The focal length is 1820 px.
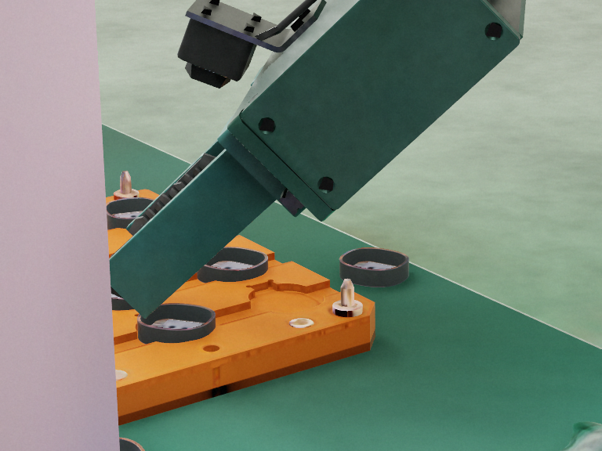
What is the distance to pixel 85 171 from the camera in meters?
0.347

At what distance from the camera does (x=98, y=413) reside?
1.194 feet

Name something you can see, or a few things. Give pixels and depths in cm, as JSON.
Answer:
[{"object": "grey round component", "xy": [393, 271], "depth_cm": 75.7}]

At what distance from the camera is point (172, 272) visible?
25.54 inches

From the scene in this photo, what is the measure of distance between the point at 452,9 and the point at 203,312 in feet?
0.612

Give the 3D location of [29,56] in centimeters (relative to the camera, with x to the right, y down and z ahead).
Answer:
(-5.0, -3.1, 33.4)

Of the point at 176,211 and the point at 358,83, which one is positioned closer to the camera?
the point at 358,83

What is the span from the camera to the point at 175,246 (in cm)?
64.5

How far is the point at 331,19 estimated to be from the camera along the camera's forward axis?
584 millimetres

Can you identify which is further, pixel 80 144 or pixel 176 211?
pixel 176 211

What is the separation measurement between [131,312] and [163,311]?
0.013 meters

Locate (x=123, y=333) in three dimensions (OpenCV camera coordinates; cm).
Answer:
(-6.6, 4.0, 67.9)

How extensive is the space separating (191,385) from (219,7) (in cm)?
13.5

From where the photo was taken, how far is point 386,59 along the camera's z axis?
56.3cm

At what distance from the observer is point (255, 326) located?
683 millimetres

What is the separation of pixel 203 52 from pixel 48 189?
0.297 m

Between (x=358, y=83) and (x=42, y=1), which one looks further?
(x=358, y=83)

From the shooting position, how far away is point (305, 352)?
0.677 m
